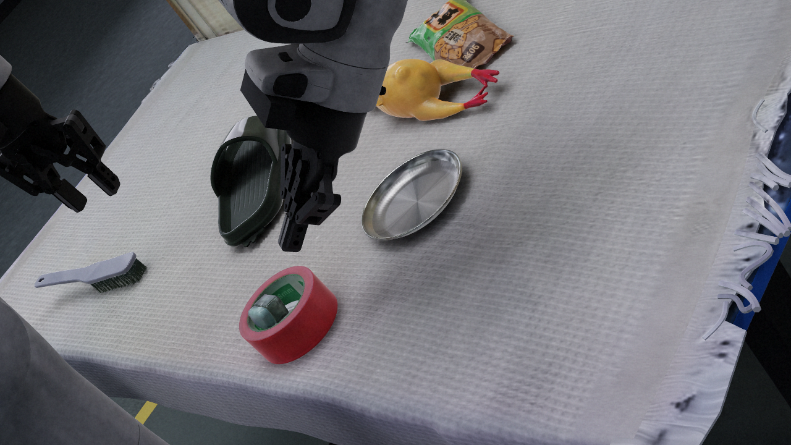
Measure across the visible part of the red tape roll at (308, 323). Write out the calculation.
Real size ~ 10.1 cm
Edges: (255, 348), (321, 282)
Apparent size = sqrt((321 - 255)**2 + (348 - 282)**2) = 93 px
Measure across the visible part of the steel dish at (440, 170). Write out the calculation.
Real size ~ 13.7 cm
Edges: (366, 234), (458, 156)
Apparent size = sqrt((458 - 366)**2 + (234 - 156)**2) = 121 px
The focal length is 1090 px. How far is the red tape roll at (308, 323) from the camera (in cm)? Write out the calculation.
Distance from the camera = focal length * real size / apparent size = 1090 * 10.1 / 93 = 118.4 cm
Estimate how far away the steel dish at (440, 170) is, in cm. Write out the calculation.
Distance from the camera = focal length * real size / apparent size = 1090 * 13.7 / 121 = 123.4 cm
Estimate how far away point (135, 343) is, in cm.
141.8
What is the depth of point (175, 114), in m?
1.91
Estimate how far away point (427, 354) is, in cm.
105.1
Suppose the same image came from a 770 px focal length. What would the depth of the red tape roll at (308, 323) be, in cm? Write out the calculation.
Distance from the camera = focal length * real size / apparent size = 770 * 10.1 / 93 = 83.6 cm
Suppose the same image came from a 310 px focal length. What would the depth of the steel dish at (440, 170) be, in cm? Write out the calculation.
Distance from the camera = focal length * real size / apparent size = 310 * 13.7 / 121 = 35.1 cm
